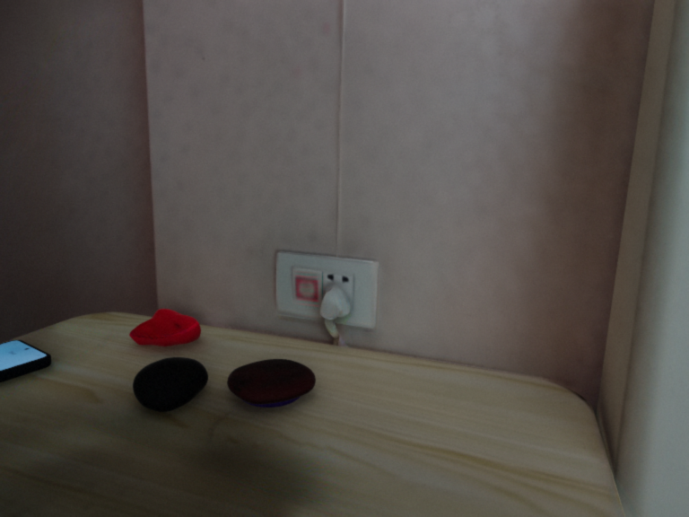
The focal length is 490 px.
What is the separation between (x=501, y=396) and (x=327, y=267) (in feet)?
0.720

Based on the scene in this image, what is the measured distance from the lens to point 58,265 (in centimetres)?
86.5

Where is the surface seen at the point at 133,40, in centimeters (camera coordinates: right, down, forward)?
(-30.9, -31.8, 72.0)

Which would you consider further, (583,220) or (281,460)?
(583,220)

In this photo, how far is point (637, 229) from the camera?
358 millimetres

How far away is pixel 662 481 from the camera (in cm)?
32.5

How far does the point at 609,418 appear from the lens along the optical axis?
1.255 ft

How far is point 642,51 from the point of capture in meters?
0.417

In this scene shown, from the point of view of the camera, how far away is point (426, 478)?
0.332 m

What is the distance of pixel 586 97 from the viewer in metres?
0.436

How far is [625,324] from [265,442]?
280 millimetres

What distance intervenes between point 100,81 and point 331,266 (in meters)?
0.506

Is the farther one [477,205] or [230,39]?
[230,39]

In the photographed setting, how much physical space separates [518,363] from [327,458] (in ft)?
0.775

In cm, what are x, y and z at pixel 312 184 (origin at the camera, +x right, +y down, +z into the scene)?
(-3.5, -8.1, 54.0)

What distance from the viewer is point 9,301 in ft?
3.084

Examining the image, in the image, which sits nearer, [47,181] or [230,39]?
[230,39]
